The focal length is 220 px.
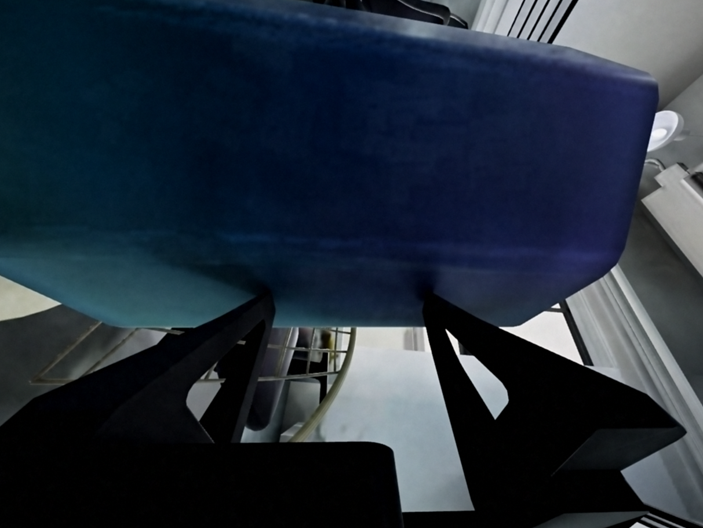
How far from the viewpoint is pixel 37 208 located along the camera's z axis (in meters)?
0.083

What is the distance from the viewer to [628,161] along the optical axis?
0.091 meters

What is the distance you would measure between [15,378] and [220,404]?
83.1 centimetres

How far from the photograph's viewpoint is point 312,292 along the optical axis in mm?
114

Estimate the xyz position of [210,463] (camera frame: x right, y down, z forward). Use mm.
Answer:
(-22, 32, 34)

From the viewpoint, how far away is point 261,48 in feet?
0.260

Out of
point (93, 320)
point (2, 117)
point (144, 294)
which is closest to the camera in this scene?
point (2, 117)

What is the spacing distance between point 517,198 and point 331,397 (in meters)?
0.306

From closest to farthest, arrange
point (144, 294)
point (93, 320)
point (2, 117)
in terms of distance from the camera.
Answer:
1. point (2, 117)
2. point (144, 294)
3. point (93, 320)

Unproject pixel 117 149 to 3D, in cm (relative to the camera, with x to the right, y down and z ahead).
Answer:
(-8.6, -4.2, 8.2)

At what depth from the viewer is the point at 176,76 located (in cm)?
7.9

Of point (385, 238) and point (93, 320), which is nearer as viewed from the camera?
point (385, 238)

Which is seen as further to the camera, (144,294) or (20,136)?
(144,294)

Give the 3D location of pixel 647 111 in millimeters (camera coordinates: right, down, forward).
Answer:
(122, -63, 88)

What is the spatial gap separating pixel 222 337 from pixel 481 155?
0.118 metres

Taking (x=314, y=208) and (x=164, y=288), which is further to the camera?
(x=164, y=288)

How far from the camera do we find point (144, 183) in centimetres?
8.3

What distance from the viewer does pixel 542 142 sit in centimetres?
8.8

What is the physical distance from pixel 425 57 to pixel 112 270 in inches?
6.25

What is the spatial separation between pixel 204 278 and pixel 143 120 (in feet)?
0.209

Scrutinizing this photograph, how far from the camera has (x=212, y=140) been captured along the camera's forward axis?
0.083 metres

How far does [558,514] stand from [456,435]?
4.3 centimetres

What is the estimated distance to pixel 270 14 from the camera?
3.22 inches
